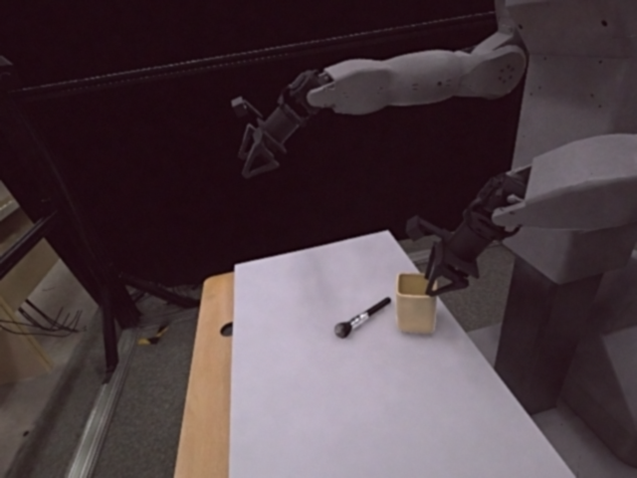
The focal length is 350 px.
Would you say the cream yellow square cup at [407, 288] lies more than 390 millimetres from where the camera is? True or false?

True

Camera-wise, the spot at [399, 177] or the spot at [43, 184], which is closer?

The spot at [43, 184]

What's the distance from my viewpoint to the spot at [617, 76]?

Approx. 470 millimetres

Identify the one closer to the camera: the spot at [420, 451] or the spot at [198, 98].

The spot at [420, 451]

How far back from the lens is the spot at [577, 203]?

Approx. 443 millimetres

